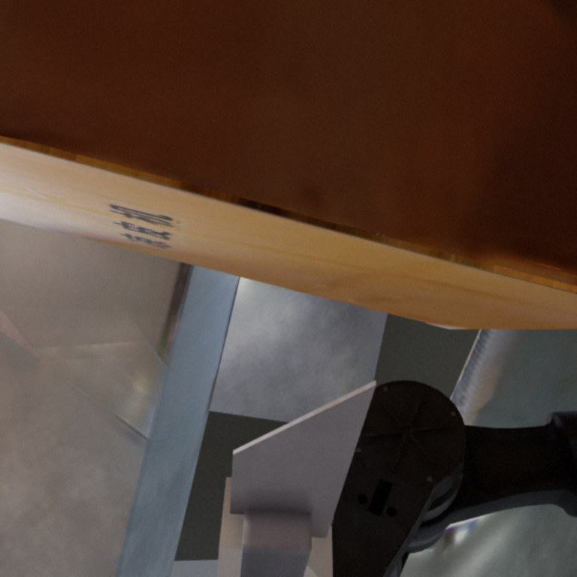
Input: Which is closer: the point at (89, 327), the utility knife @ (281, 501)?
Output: the utility knife @ (281, 501)
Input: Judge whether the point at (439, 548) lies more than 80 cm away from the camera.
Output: yes
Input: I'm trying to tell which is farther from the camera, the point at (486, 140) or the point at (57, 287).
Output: the point at (57, 287)
